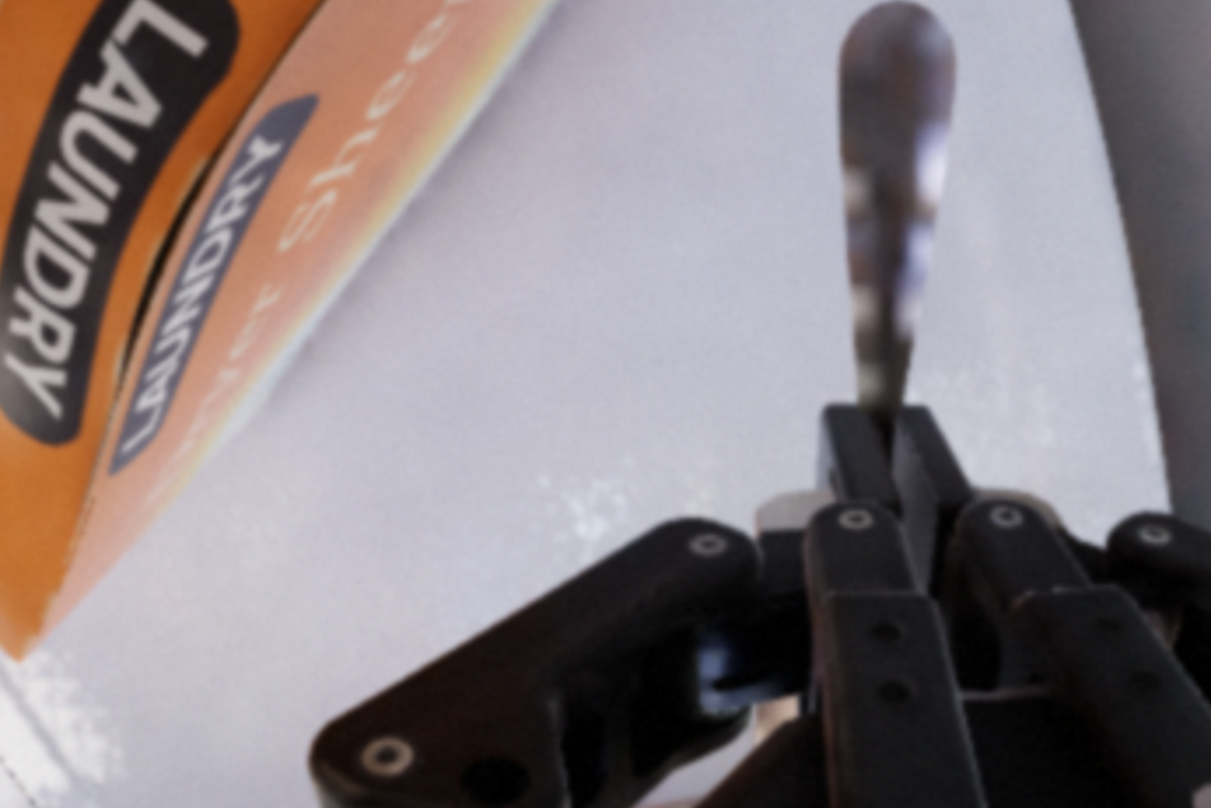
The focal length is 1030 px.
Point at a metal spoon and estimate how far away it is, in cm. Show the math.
Pixel: (904, 78)
Edge pixels: (896, 0), (896, 411)
Span in the image = 411 - 0 = 411 px
Physical span ≈ 6.3 cm
Distance from the camera = focal length × physical span / span in the image = 1030 × 6.3 / 411 = 15.8 cm
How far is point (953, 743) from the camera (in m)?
0.08
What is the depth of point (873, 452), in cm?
14.7
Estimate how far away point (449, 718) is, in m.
0.09
